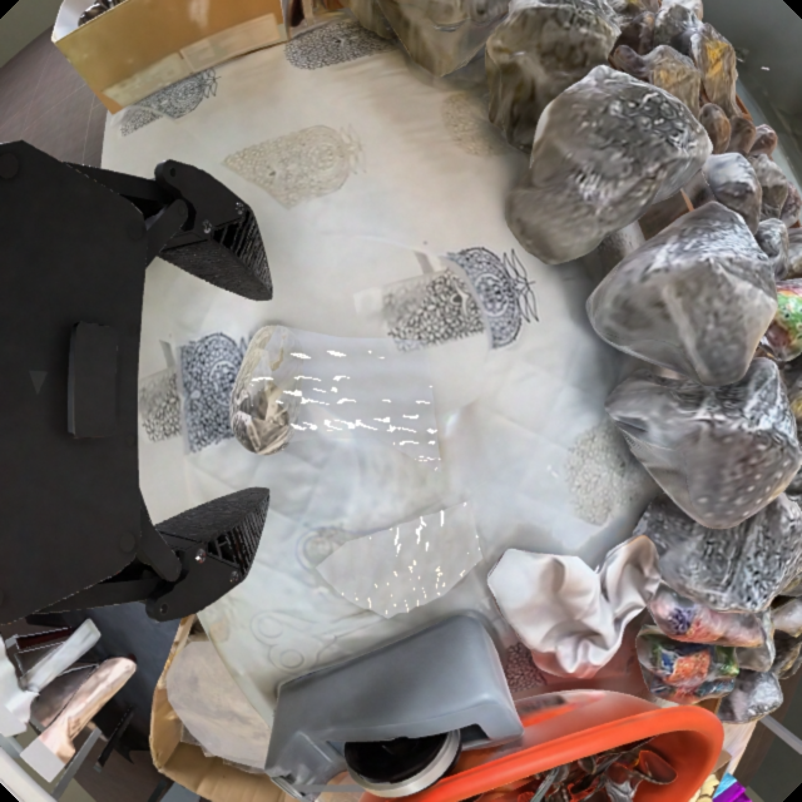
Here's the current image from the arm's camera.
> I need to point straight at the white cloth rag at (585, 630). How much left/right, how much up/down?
20.1 cm to the right and 17.9 cm down.
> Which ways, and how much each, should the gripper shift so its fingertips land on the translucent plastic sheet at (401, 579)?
5.8 cm to the right, 13.5 cm down and 7.1 cm forward.
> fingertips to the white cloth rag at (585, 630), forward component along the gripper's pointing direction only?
About 6.1 cm.
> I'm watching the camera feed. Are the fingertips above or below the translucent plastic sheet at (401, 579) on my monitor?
Above.
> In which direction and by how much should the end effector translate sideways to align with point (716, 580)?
28.6 cm to the right.
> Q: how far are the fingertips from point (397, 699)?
About 21.5 cm.
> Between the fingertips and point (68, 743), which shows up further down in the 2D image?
Point (68, 743).
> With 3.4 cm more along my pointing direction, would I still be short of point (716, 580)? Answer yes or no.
No.
